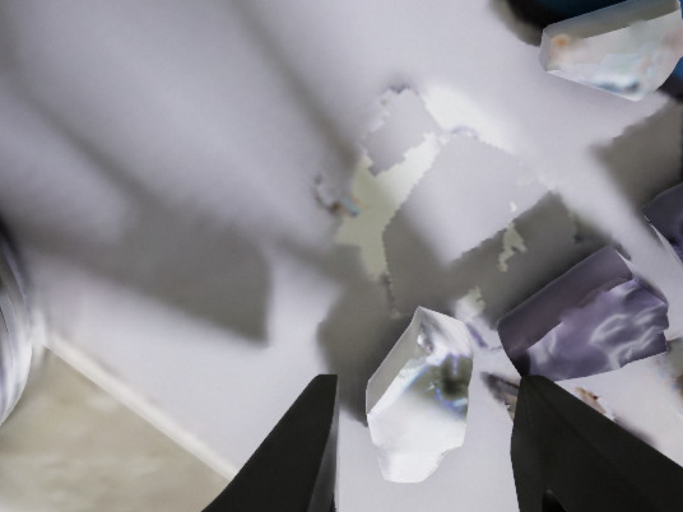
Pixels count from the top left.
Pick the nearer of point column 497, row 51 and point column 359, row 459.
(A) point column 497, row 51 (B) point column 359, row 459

(A)

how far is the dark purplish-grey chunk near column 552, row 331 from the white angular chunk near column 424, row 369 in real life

1.8 cm

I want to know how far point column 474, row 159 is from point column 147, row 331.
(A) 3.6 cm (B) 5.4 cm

(B)

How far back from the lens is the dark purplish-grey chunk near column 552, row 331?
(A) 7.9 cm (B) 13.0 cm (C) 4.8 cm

(A)

